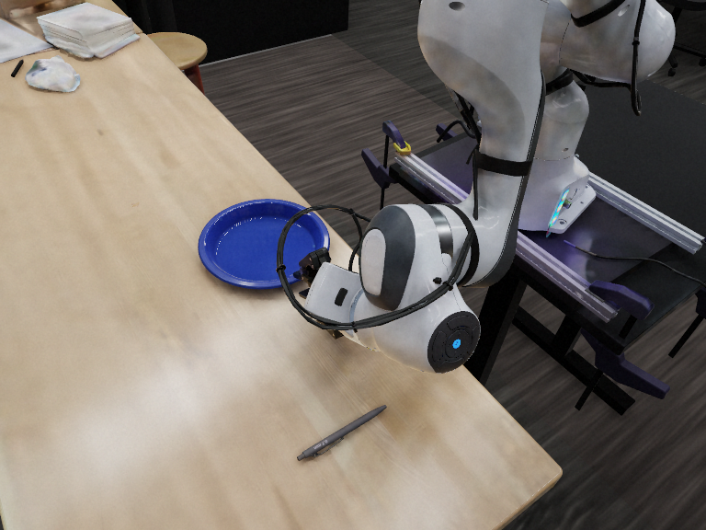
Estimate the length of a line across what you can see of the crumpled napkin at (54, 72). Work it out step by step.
Physical size ≈ 11.7 cm
Opposite edges: (28, 70), (79, 75)
Size in pixels = √((79 - 28)² + (75 - 70)²) = 51 px
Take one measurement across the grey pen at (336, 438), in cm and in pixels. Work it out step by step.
Physical size ≈ 13.2 cm
Opposite edges: (299, 460), (385, 409)
Size in pixels = √((385 - 299)² + (460 - 409)²) = 100 px
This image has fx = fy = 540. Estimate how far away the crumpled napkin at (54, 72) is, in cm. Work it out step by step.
Distance from the camera = focal length × physical size / size in pixels = 540 × 11.7 / 51 = 123.9 cm
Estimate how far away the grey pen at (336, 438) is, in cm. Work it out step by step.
Distance from the camera = focal length × physical size / size in pixels = 540 × 13.2 / 100 = 71.3 cm
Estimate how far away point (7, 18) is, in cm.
153.0
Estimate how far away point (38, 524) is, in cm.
60.7
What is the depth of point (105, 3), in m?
1.650
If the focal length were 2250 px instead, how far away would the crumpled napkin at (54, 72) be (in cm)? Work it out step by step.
Distance from the camera = focal length × physical size / size in pixels = 2250 × 11.7 / 51 = 516.2 cm
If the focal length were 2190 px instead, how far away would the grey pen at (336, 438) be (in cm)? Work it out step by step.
Distance from the camera = focal length × physical size / size in pixels = 2190 × 13.2 / 100 = 289.1 cm
